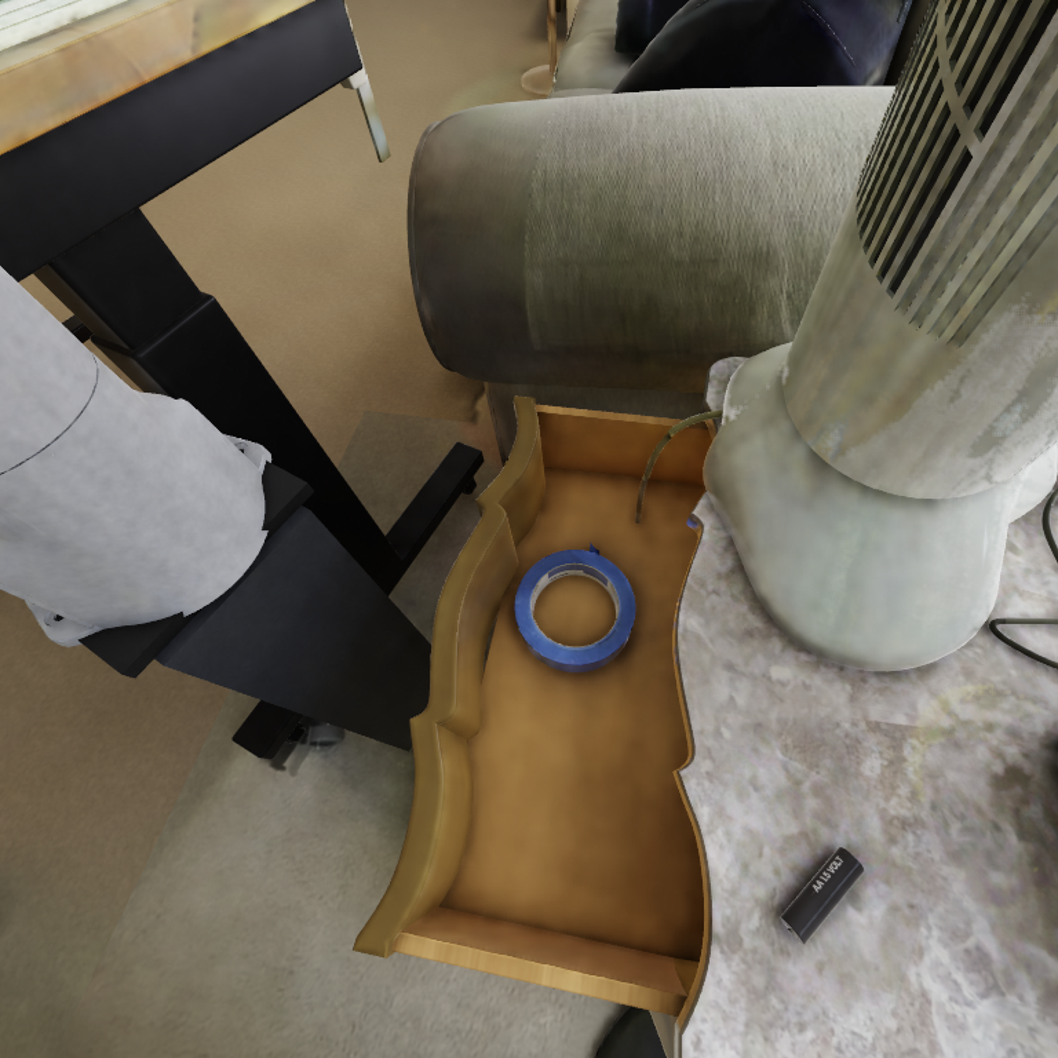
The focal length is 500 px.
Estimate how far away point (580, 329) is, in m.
0.479
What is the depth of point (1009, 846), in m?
0.273
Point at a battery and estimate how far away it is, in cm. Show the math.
Position in the image: (828, 885)
Edge pixels: (790, 932), (853, 857)
Size in pixels = √((853 − 790)² + (932 − 857)²) = 98 px
True size ≈ 5.0 cm
Depth = focal length × true size ÷ size in pixels = 500 × 5.0 ÷ 98 = 25.5 cm
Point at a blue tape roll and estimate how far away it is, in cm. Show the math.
Position in the image: (617, 637)
Edge pixels: (531, 567), (618, 654)
Size in pixels = √((618 − 531)² + (654 − 567)²) = 123 px
True size ≈ 11.0 cm
Depth = focal length × true size ÷ size in pixels = 500 × 11.0 ÷ 123 = 44.7 cm
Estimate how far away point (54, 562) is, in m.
0.285
